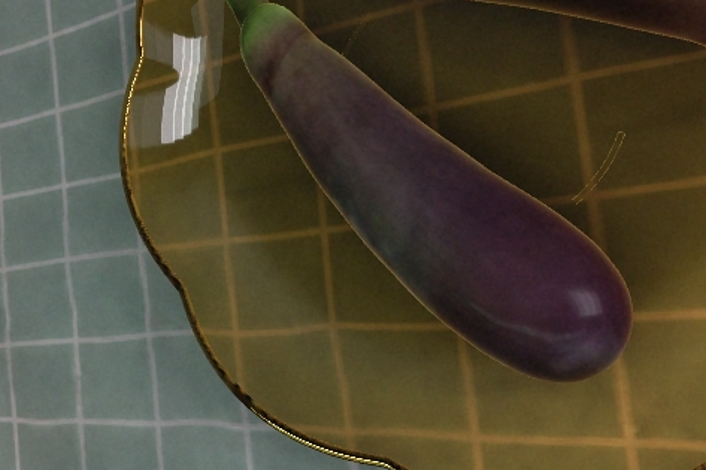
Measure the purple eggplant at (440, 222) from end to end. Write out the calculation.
Physical span ≈ 13.4 cm
Opposite edges: (255, 83), (619, 358)
Span in pixels = √((619 - 255)² + (358 - 83)²) = 456 px
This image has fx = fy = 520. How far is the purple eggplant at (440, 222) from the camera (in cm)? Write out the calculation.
Depth = focal length · physical span / span in pixels = 520 · 13.4 / 456 = 15.3 cm
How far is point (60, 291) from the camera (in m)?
0.267
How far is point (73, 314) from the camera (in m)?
0.263
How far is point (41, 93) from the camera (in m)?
0.275
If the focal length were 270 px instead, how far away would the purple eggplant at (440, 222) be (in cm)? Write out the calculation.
Depth = focal length · physical span / span in pixels = 270 · 13.4 / 456 = 7.9 cm
